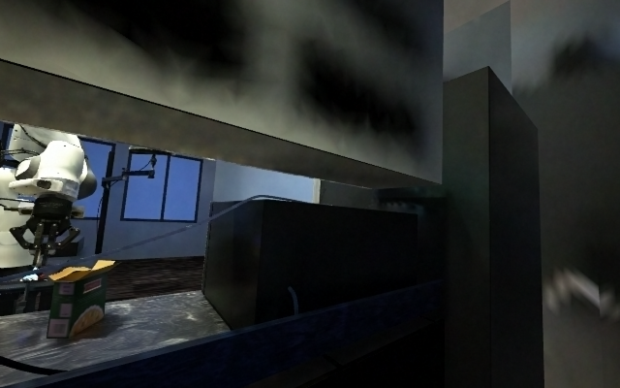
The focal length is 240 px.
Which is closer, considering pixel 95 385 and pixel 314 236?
pixel 95 385

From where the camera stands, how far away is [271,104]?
1.538ft

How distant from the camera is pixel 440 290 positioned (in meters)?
0.916

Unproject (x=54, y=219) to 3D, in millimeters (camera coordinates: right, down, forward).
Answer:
(-694, 70, 658)

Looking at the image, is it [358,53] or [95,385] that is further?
[358,53]

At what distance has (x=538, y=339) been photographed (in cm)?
120.4

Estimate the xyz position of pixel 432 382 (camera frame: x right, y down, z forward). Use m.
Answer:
(0.413, 0.636, 0.817)

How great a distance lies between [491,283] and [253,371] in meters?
0.794

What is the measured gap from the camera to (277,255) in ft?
1.825

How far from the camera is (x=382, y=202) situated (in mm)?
1160

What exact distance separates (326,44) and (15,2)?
492 mm

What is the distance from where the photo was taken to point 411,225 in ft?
2.910

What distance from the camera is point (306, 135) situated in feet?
1.704

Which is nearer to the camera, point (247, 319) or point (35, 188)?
point (247, 319)

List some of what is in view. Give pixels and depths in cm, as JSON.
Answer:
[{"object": "pasta box", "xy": [73, 315], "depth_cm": 56.2}]

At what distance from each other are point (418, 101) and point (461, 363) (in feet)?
2.997

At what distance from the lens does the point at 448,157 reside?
37.18 inches

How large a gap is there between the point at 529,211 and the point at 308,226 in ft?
3.992
